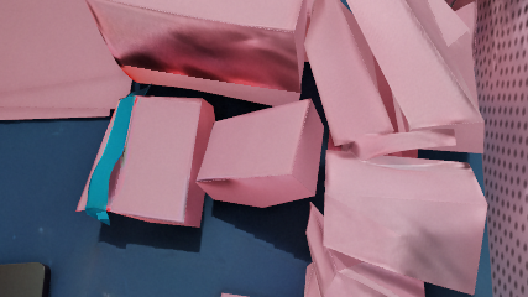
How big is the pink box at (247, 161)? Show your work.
Physical size ≈ 10.1 cm
Opposite edges: (198, 173), (321, 145)
Apparent size = √((321 - 198)² + (173 - 145)²) = 126 px
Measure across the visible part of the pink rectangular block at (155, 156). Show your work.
Physical size ≈ 10.6 cm
Opposite edges: (137, 218), (173, 97)
Apparent size = √((173 - 137)² + (218 - 97)²) = 126 px
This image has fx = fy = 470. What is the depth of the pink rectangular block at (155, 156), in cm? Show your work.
Distance from the camera = focal length × physical size / apparent size = 470 × 10.6 / 126 = 39.5 cm
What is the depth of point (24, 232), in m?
0.399
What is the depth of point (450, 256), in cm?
27.9
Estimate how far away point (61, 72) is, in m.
0.438
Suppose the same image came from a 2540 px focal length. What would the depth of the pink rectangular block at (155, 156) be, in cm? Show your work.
Distance from the camera = focal length × physical size / apparent size = 2540 × 10.6 / 126 = 213.7 cm
